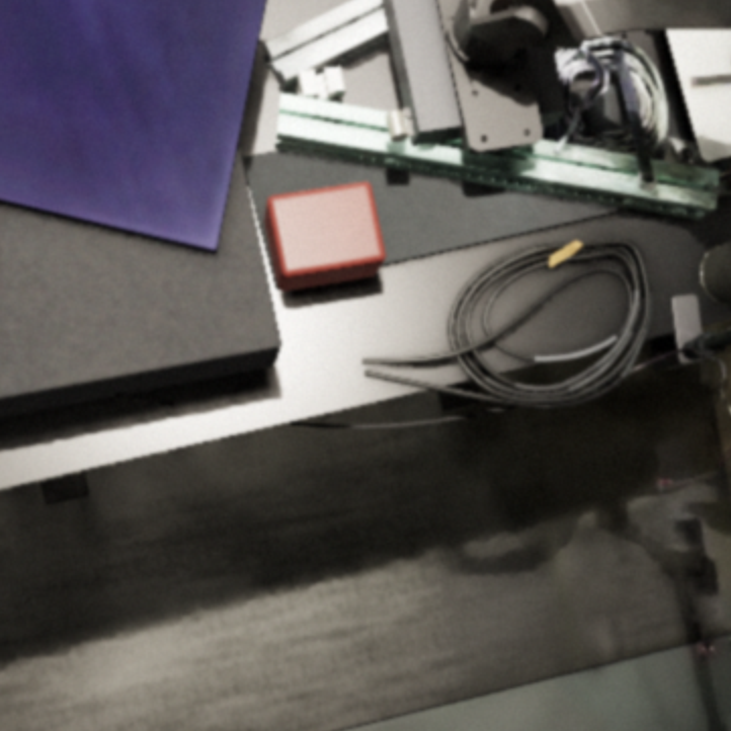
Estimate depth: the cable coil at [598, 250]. 1.017 m.
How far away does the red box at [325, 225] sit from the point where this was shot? 0.906 m.
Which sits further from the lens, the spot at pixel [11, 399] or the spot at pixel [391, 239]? The spot at pixel [391, 239] sits farther back.
